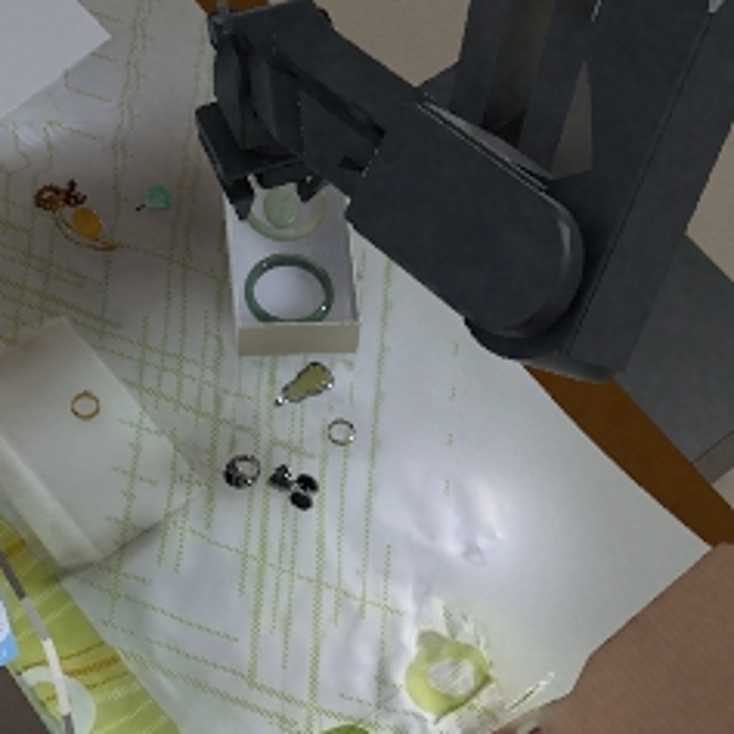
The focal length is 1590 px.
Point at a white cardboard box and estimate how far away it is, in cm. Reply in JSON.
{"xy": [249, 249], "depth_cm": 132.2}
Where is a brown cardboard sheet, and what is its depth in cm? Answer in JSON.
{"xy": [723, 658], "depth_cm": 121.5}
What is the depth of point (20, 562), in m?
1.188
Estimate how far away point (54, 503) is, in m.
1.215
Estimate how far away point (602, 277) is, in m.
0.878
